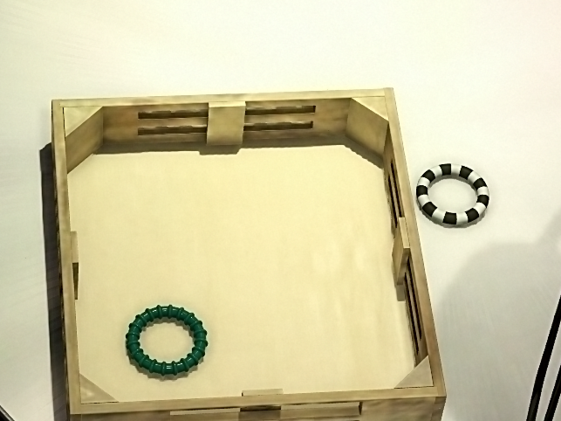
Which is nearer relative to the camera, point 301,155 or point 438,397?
point 438,397

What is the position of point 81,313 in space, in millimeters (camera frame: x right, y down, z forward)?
(-156, 81, 1760)

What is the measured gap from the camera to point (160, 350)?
174.5cm

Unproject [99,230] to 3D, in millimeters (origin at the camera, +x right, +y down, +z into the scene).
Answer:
(-147, 16, 1809)

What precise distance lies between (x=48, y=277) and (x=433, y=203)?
0.325 m

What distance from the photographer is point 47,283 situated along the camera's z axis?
1778mm

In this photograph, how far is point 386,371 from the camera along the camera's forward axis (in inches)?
68.83

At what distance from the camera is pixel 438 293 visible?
1800mm

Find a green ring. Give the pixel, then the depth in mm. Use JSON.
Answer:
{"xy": [133, 338], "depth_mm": 1737}

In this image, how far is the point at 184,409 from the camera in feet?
5.431

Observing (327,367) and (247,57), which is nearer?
(327,367)

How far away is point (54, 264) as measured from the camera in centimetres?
179.0

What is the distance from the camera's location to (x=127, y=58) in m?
1.924

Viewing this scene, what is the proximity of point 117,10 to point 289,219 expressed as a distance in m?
0.268

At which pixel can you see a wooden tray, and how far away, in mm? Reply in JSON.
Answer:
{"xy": [285, 238], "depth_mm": 1818}

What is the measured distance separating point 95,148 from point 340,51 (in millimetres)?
241

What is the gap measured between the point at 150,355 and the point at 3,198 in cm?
19.3

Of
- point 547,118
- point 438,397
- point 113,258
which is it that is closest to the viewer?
point 438,397

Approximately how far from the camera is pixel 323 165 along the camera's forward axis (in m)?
1.865
